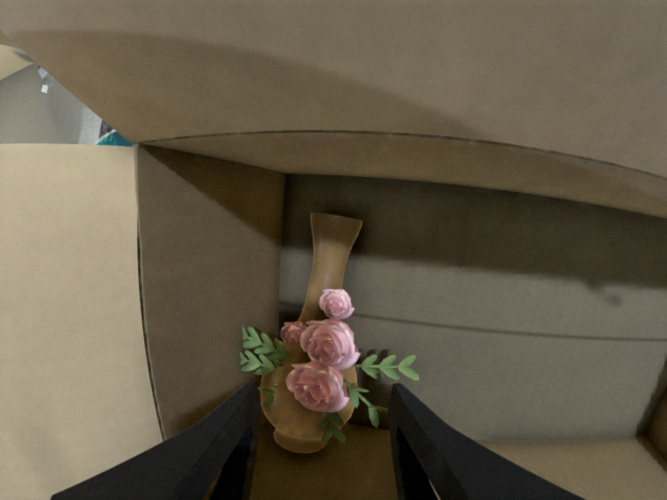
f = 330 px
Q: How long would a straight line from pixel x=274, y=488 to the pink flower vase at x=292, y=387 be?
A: The straight-line distance between pixel x=274, y=488 and the pink flower vase at x=292, y=387 is 5.3 cm.
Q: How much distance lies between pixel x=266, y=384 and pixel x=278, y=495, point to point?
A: The estimated distance from pixel x=278, y=495 to pixel x=266, y=384 is 5.4 cm.
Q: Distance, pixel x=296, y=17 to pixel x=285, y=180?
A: Going straight from pixel x=296, y=17 to pixel x=285, y=180 covers 13.7 cm.
